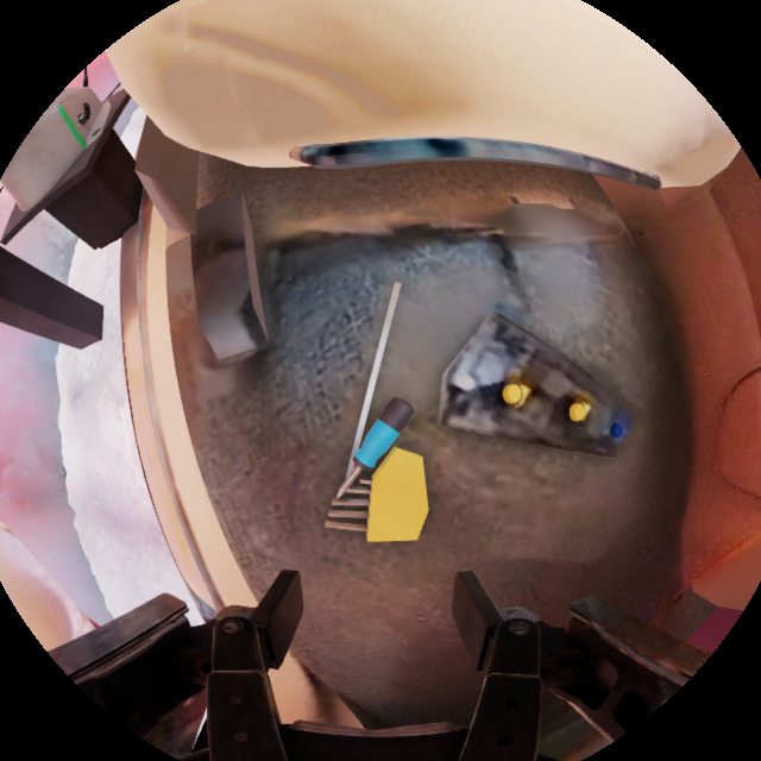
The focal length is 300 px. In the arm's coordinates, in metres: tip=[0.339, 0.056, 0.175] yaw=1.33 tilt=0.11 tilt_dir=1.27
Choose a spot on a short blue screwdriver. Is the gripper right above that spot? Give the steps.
Short blue screwdriver: at (371, 446)
Where the gripper would land: (361, 504)
Gap right in the picture ~ 0.006 m
Gap up in the picture ~ 0.050 m
Picture right, in the arm's axes = (cos(yaw), sin(yaw)) = (cos(1.33), sin(1.33)) = (0.238, 0.971)
Picture up, in the arm's axes = (-sin(yaw), cos(yaw)) = (-0.971, 0.238)
Move = gap right * picture right + gap up * picture up = 0.006 * (0.238, 0.971) + 0.050 * (-0.971, 0.238) = (-0.047, 0.018) m
Goal = tip + move = (0.339, 0.056) + (-0.047, 0.018) = (0.292, 0.074) m
Length of the move = sqrt((-0.047)**2 + 0.018**2) = 0.050 m
Lined up (within 0.02 m)? 0.050 >= 0.02, so no
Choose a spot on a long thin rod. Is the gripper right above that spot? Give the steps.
Long thin rod: at (390, 312)
Where the gripper would land: (361, 504)
Gap right in the picture ~ 0.022 m
Gap up in the picture ~ 0.155 m
Picture right, in the arm's axes = (cos(yaw), sin(yaw)) = (cos(1.33), sin(1.33)) = (0.238, 0.971)
Picture up, in the arm's axes = (-sin(yaw), cos(yaw)) = (-0.971, 0.238)
Move = gap right * picture right + gap up * picture up = 0.022 * (0.238, 0.971) + 0.155 * (-0.971, 0.238) = (-0.145, 0.058) m
Goal = tip + move = (0.339, 0.056) + (-0.145, 0.058) = (0.194, 0.114) m
Length of the move = sqrt((-0.145)**2 + 0.058**2) = 0.156 m
Lined up (within 0.02 m)? 0.156 >= 0.02, so no
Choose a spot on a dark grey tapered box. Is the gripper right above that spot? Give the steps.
Dark grey tapered box: at (557, 412)
Where the gripper would land: (361, 504)
Gap right in the picture ~ 0.160 m
Gap up in the picture ~ 0.072 m
Picture right, in the arm's axes = (cos(yaw), sin(yaw)) = (cos(1.33), sin(1.33)) = (0.238, 0.971)
Picture up, in the arm's axes = (-sin(yaw), cos(yaw)) = (-0.971, 0.238)
Move = gap right * picture right + gap up * picture up = 0.160 * (0.238, 0.971) + 0.072 * (-0.971, 0.238) = (-0.032, 0.172) m
Goal = tip + move = (0.339, 0.056) + (-0.032, 0.172) = (0.307, 0.228) m
Length of the move = sqrt((-0.032)**2 + 0.172**2) = 0.175 m
Lined up (within 0.02 m)? 0.175 >= 0.02, so no
